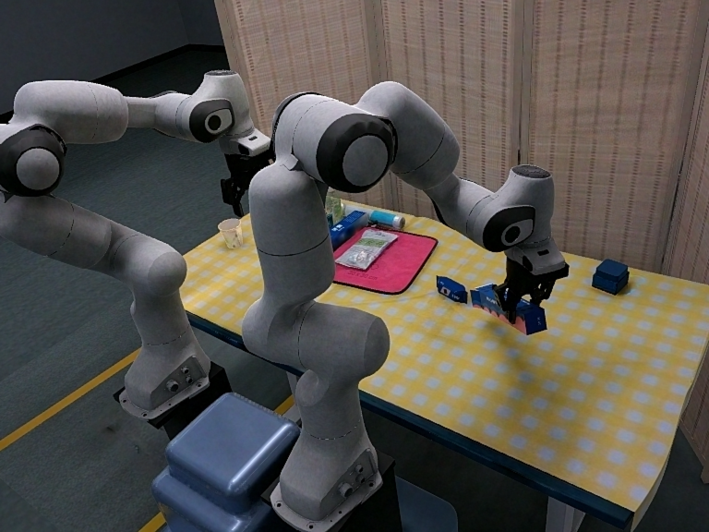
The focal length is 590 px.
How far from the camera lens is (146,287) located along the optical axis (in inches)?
46.26

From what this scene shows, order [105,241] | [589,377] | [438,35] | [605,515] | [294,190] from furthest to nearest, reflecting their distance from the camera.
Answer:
[438,35]
[589,377]
[105,241]
[605,515]
[294,190]

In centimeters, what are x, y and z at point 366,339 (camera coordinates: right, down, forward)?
(1.9, 11.1, 89.6)

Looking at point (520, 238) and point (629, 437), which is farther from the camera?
point (629, 437)

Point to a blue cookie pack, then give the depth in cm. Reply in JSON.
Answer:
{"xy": [461, 294], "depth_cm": 152.4}

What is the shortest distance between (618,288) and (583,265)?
5.50 inches

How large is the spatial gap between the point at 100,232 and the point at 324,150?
58.5 centimetres

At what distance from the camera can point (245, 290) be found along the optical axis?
67.40 inches

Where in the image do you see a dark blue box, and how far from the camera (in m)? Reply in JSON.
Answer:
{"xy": [618, 276], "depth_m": 1.461}

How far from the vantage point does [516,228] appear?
3.405 feet

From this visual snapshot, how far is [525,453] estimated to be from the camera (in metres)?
1.138

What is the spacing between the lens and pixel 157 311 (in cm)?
126.2

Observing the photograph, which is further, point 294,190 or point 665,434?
point 665,434

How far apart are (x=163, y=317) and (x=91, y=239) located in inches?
9.91

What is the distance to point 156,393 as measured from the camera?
52.18 inches

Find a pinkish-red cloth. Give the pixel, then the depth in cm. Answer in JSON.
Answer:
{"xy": [397, 256], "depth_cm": 174.9}

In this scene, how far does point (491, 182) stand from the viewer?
207.9 centimetres

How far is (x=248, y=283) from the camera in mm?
1741

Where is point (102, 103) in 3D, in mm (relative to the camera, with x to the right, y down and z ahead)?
(-447, -288, 1052)

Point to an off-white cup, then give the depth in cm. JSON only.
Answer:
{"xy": [230, 228], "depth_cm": 193.7}

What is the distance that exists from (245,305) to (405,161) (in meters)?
0.913
